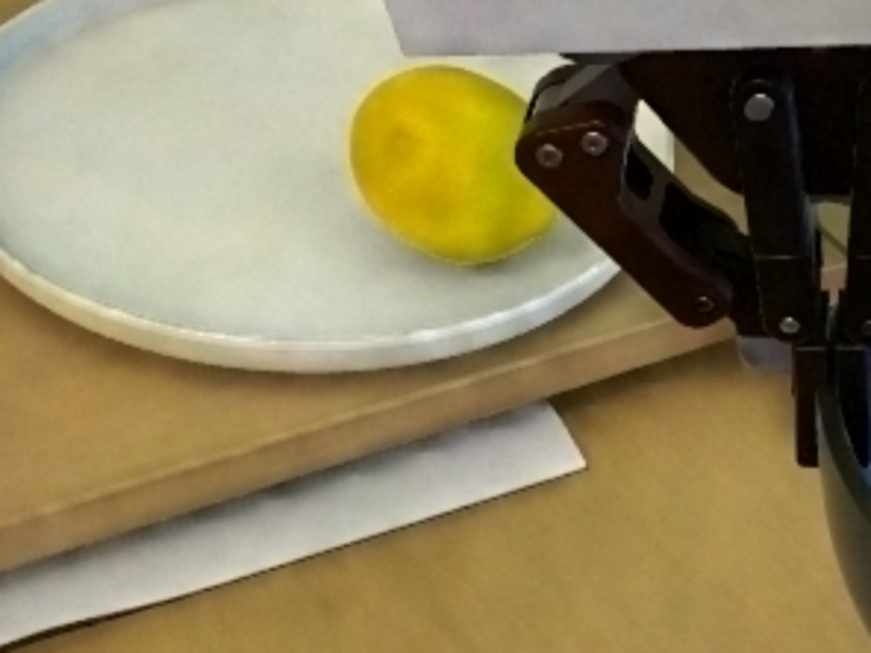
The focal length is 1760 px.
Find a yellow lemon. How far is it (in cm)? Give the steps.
Position in the image: (404, 148)
Opposite edges: (420, 67), (475, 264)
Apparent size = √((475 - 420)² + (264 - 67)²) = 205 px
Real size ≈ 6.7 cm
Distance = focal length × real size / apparent size = 1760 × 6.7 / 205 = 57.5 cm
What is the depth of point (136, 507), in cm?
52.3
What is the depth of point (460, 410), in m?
0.573
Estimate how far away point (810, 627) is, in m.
0.547
